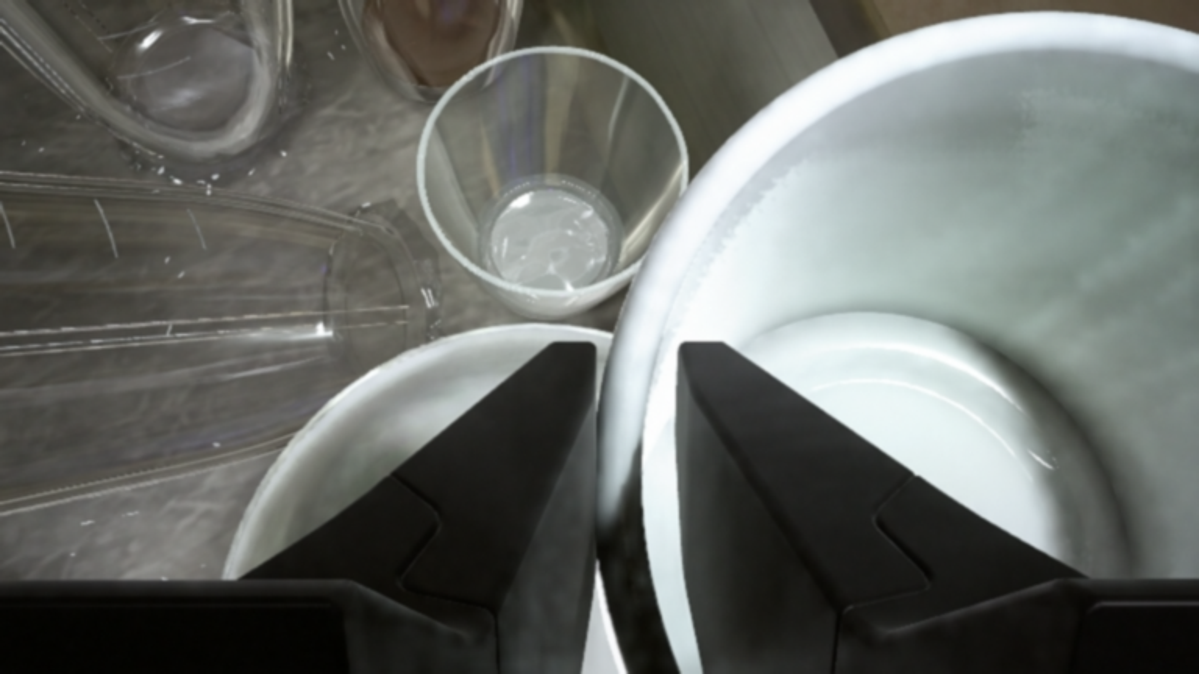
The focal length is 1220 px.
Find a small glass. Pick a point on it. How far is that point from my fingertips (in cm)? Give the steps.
Where the fingertips would meet: at (625, 397), depth ≈ 11.2 cm
Small glass: at (584, 197), depth ≈ 40.4 cm
Ahead = object depth - fingertip depth = 40.4 - 11.2 = 29.2 cm
Right of the fingertips ≈ -0.7 cm
Down from the fingertips ≈ -5.2 cm
Distance = √(ahead² + right² + down²) = √(29.2² + (-0.7)² + (-5.2)²) = 29.7 cm
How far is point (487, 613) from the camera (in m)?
0.060
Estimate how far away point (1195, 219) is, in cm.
13.2
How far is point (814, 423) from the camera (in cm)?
8.6
